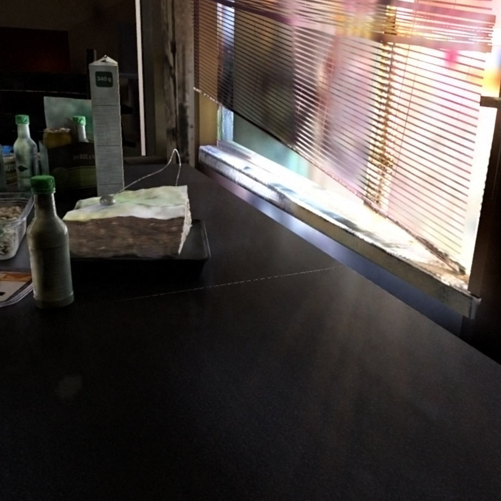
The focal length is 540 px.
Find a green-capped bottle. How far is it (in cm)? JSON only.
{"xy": [43, 236], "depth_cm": 65.1}
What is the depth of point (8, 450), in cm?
44.5
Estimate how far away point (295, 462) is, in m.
0.450
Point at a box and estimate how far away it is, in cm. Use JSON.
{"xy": [101, 71], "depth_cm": 92.1}
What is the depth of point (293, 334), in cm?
65.6
